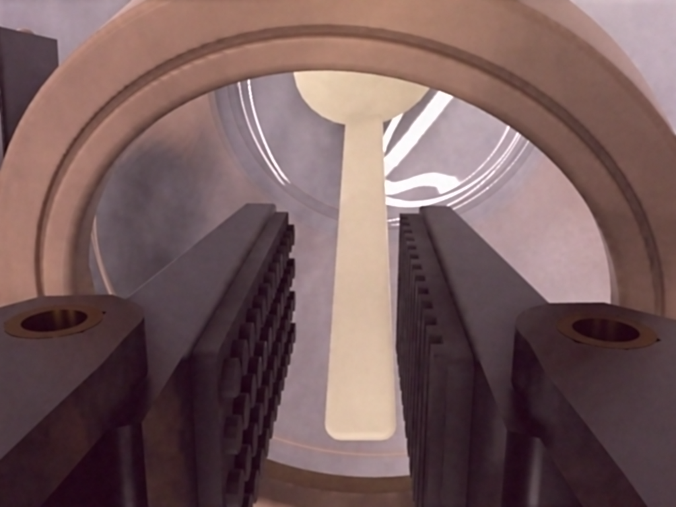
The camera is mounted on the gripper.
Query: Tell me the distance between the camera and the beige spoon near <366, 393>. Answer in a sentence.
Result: I'd estimate 4.1 in.
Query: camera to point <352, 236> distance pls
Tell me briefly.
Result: Close to 4.6 in.
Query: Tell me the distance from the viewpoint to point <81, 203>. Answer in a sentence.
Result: It's about 2.9 in away.
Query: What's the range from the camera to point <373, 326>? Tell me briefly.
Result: Maybe 4.3 in.
